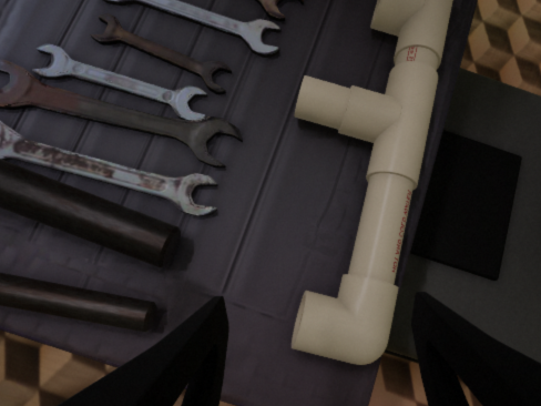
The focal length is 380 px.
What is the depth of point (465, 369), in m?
0.08
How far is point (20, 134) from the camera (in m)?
0.27
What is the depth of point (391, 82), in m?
0.29
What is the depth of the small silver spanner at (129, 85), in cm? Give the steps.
Actual span ≈ 10.7 cm
Edges: (51, 62), (189, 103)
Span in the image = sqrt((189 - 51)^2 + (103 - 62)^2) = 144 px
Distance = focal length * actual span / span in the image = 380 * 10.7 / 144 = 28.2 cm
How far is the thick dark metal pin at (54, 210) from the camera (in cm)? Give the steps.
Actual span ≈ 2.9 cm
Edges: (48, 226), (65, 184)
Span in the image = sqrt((65 - 48)^2 + (226 - 184)^2) = 45 px
Distance = focal length * actual span / span in the image = 380 * 2.9 / 45 = 24.5 cm
